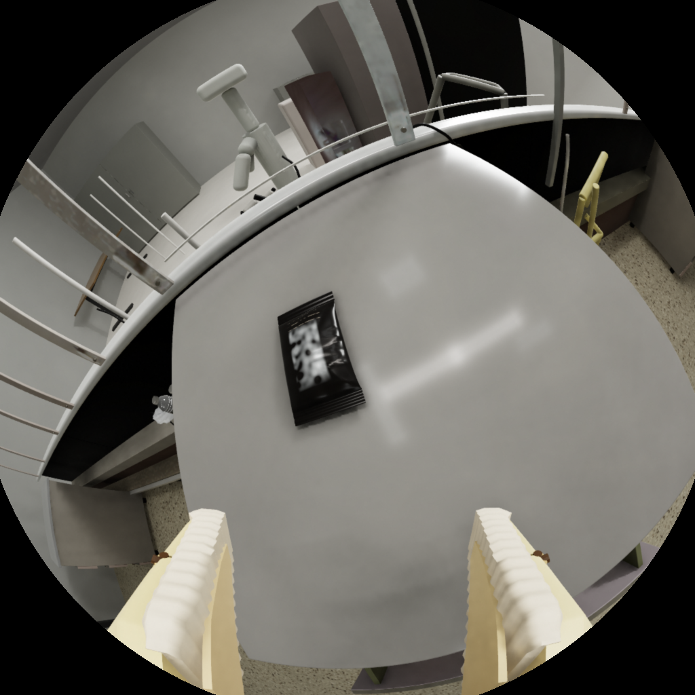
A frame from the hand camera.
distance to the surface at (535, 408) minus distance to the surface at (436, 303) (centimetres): -6.4
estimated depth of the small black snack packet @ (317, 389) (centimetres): 21.6
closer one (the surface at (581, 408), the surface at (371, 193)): surface at (581, 408)
